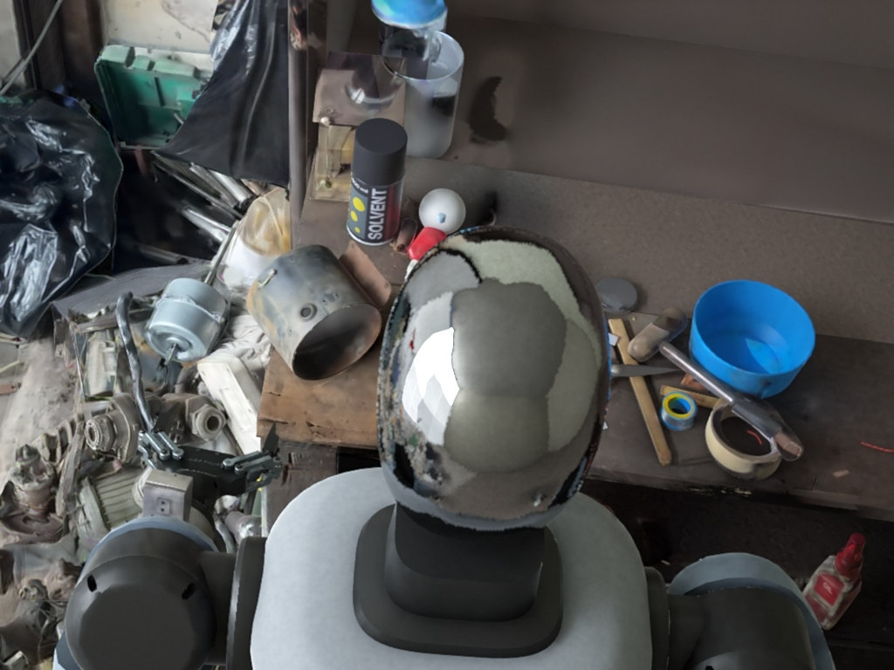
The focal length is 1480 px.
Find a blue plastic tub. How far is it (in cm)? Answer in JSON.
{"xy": [732, 323], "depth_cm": 185.8}
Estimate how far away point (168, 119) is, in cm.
254.4
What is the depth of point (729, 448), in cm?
170.7
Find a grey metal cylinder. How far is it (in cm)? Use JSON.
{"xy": [324, 291], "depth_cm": 166.8}
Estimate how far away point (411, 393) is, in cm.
79.0
